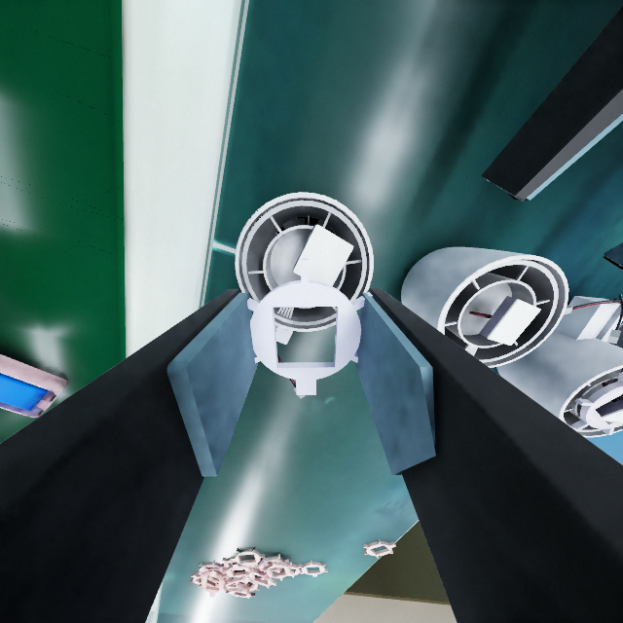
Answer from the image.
(1) Which sits closer to the camera, pixel 622,235 or the ring at 262,330, in this frame?
a. the ring at 262,330 b. pixel 622,235
Solution: a
(2) am i right that pixel 123,15 is further from camera than pixel 318,561
a. No b. Yes
Solution: a
(3) Kindly provide the distance between pixel 202,409 and the ring at 262,330.
a. 0.9 inches b. 1.9 inches c. 0.6 inches d. 1.3 inches
Solution: d
(4) Please tell me the depth of pixel 334,135 as seen from the camera.
a. 4.6 inches b. 8.5 inches
Solution: a
(5) Of pixel 454,67 and pixel 202,409, which has the smaller depth?
a. pixel 454,67 b. pixel 202,409
Solution: b
